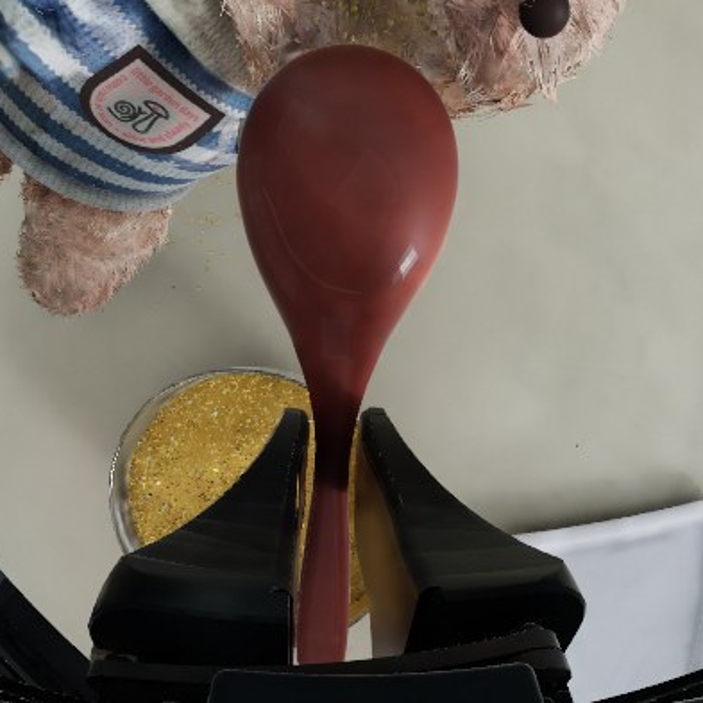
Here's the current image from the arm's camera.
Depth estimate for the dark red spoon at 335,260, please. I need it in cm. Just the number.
8.9
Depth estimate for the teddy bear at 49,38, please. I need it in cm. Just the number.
9.4
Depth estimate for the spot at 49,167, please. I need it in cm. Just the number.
13.8
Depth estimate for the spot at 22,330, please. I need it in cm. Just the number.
31.3
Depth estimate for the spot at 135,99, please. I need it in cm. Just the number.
11.7
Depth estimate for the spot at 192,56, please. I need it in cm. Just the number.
11.2
